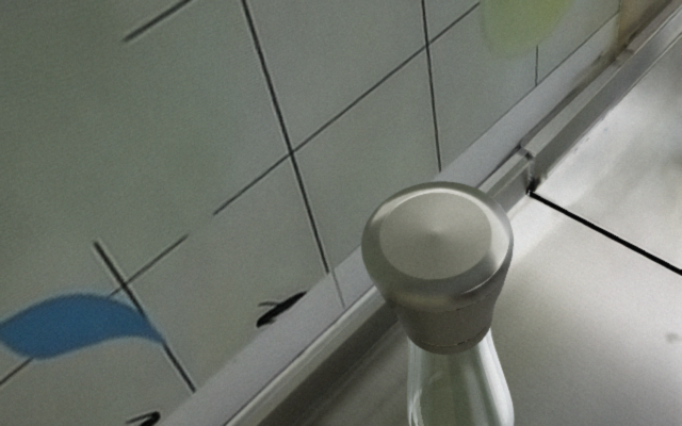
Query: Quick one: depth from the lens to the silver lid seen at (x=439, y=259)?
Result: Approx. 0.302 m
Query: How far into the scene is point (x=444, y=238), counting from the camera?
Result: Approx. 0.309 m
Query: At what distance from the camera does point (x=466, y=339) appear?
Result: Approx. 0.334 m
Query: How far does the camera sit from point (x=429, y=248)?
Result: Approx. 0.306 m
